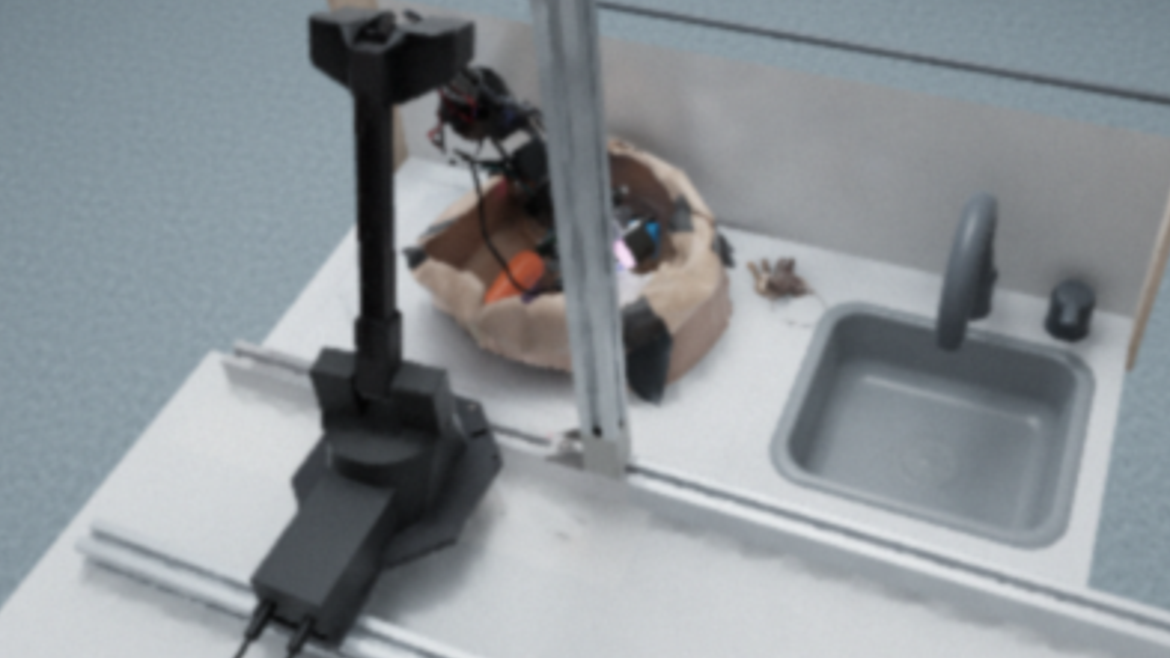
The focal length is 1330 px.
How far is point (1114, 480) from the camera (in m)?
1.92
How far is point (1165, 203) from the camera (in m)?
1.07
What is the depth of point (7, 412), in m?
2.19
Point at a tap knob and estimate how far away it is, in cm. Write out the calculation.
Position in the image: (1076, 302)
Endpoints: (1062, 338), (1080, 280)
Apparent size = sqrt((1080 - 1062)**2 + (338 - 280)**2) = 61 px
True size ~ 5.2 cm
Distance = focal length * true size / apparent size = 1330 * 5.2 / 61 = 113.4 cm
